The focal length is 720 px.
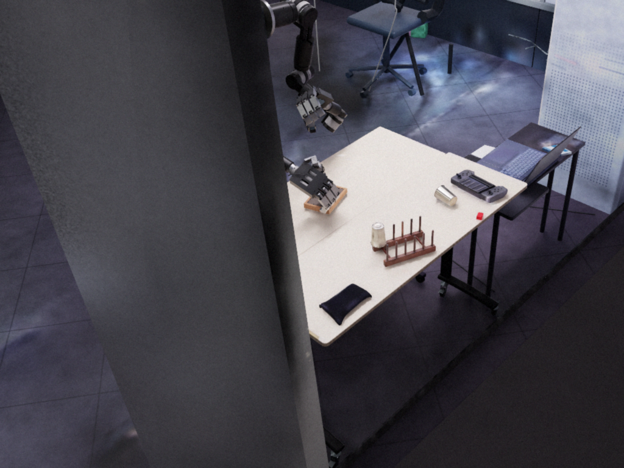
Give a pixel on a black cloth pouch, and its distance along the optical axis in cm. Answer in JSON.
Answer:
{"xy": [358, 294], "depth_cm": 258.3}

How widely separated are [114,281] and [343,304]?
81.4 cm

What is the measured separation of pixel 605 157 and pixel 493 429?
1.752 m

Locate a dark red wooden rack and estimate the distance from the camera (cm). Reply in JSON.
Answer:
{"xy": [402, 257], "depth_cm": 272.5}

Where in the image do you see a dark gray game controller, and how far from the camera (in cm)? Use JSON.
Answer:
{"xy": [479, 184], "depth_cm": 304.1}

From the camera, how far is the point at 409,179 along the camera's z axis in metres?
3.164

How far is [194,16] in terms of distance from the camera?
1.565 metres

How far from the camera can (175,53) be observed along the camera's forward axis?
162.9 centimetres

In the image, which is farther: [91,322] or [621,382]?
[91,322]

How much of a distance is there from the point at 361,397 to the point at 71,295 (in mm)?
1698

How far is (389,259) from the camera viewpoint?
2.719m

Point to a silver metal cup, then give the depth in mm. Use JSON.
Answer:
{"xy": [379, 228], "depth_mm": 2731}

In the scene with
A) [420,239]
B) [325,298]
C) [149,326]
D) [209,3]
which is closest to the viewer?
[209,3]

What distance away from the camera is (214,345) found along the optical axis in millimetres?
2286

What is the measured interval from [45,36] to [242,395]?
1327mm

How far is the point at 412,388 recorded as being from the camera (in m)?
3.236

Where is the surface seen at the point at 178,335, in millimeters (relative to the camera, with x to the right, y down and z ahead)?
(-421, 319, 2273)

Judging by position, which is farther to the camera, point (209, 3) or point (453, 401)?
point (453, 401)

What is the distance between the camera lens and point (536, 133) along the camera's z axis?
3679mm

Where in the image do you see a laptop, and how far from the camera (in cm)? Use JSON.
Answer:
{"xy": [523, 169], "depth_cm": 340.4}

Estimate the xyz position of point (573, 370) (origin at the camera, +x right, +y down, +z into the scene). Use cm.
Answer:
(118.0, 61.4, 325.4)

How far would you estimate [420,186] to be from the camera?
3119 mm
